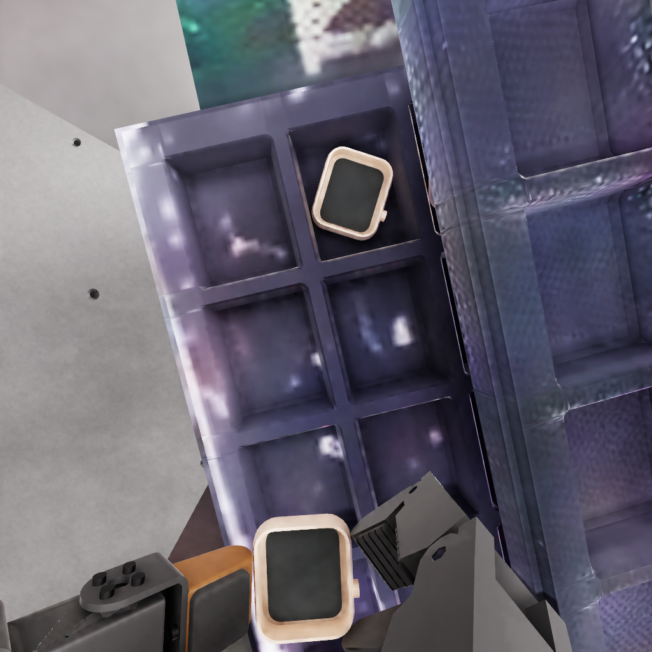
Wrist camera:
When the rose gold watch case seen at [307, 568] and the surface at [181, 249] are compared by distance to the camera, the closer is the rose gold watch case seen at [307, 568].
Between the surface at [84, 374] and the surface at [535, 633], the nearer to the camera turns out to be the surface at [535, 633].
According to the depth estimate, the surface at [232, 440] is 0.19 metres from the camera.
